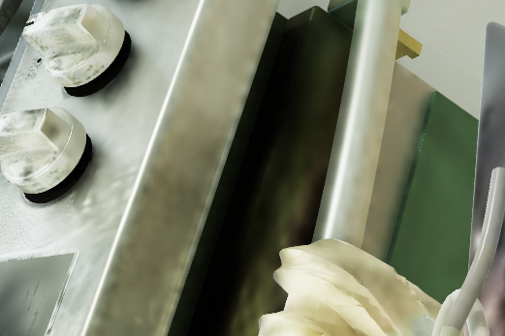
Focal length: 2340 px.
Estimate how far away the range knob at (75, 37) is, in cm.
136.0
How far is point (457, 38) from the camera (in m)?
1.630
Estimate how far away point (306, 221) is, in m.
1.399
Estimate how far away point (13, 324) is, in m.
1.236
